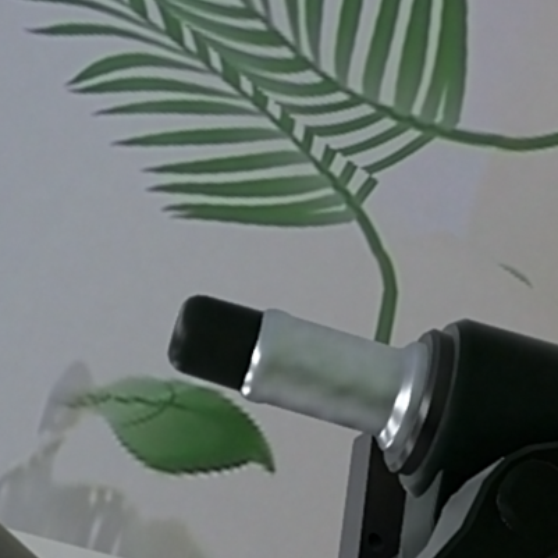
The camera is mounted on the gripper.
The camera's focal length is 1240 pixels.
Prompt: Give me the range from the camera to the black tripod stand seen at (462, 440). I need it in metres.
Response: 0.160

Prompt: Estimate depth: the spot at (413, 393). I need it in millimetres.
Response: 164

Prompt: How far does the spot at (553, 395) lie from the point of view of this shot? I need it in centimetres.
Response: 16.2

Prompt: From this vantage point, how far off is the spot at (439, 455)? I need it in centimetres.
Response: 16.1

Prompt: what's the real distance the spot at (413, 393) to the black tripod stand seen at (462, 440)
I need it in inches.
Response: 0.4

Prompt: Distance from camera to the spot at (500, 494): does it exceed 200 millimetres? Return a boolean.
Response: False

